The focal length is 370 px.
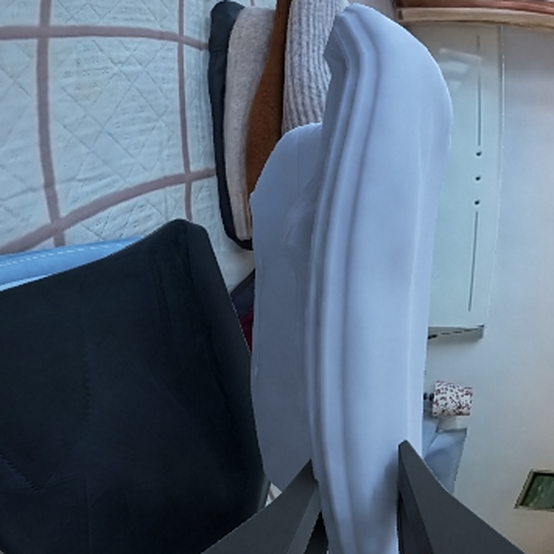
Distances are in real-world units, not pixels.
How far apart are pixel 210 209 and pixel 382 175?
40.7cm

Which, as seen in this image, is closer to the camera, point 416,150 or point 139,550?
point 416,150

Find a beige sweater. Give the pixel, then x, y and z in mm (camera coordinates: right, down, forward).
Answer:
(249, 25), at (-47, -290, 368)

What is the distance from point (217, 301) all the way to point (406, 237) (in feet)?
0.74

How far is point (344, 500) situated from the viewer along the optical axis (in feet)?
0.25

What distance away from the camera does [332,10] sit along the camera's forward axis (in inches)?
13.05

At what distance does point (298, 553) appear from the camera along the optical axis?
56 millimetres

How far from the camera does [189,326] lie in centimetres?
25.5

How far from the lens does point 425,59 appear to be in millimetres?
81

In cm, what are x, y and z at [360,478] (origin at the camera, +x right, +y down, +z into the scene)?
(1.8, 4.6, 7.5)

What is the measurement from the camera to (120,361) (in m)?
0.20

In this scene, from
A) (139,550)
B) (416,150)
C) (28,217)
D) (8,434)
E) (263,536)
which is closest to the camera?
(263,536)

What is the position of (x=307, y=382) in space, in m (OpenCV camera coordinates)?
(0.006, 0.022, 0.075)

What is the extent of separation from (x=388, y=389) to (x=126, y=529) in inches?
7.79

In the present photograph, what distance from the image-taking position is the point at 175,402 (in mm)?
231

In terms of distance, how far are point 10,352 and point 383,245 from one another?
0.544 feet

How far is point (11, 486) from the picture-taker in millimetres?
126

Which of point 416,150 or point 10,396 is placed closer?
point 416,150
